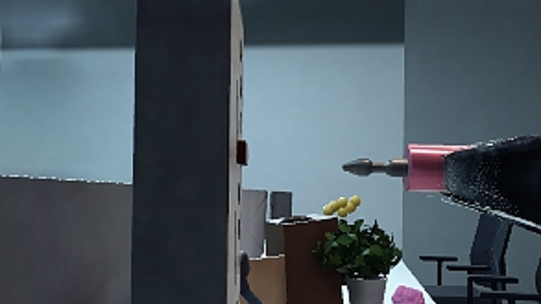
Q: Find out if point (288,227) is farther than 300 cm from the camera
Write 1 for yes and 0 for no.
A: 0
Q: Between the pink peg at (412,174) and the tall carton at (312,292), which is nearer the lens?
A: the pink peg
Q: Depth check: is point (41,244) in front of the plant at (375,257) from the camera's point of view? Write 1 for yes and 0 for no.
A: 1
